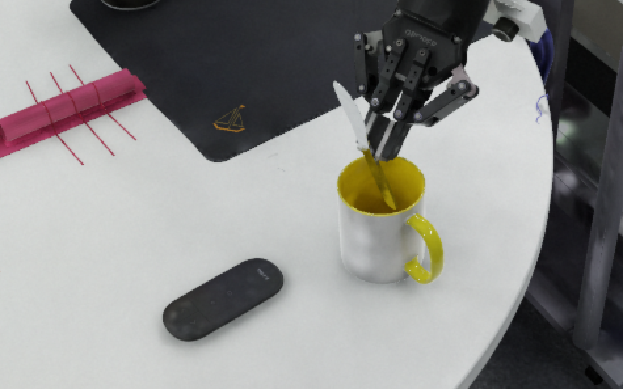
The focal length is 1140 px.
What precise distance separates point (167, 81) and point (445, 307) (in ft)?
1.472

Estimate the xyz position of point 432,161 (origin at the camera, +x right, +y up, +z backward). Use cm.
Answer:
(12.7, 3.5, -119.9)

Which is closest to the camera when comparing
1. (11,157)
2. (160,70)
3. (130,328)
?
(130,328)

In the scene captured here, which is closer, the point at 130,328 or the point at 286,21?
the point at 130,328

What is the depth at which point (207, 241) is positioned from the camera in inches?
44.77

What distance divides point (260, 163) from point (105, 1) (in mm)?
351

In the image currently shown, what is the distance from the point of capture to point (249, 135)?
4.070 ft

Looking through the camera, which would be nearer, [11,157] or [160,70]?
[11,157]

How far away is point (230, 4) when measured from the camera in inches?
55.66

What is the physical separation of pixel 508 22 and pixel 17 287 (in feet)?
1.722

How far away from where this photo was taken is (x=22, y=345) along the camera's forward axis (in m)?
1.061

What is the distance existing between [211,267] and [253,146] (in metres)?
0.172

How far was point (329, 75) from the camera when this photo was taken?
1.306 m

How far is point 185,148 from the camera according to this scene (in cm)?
123.5

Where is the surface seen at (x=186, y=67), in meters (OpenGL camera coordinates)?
(-0.144, 0.148, -1.330)

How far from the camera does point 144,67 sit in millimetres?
1334

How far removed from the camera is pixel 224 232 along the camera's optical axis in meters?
1.145
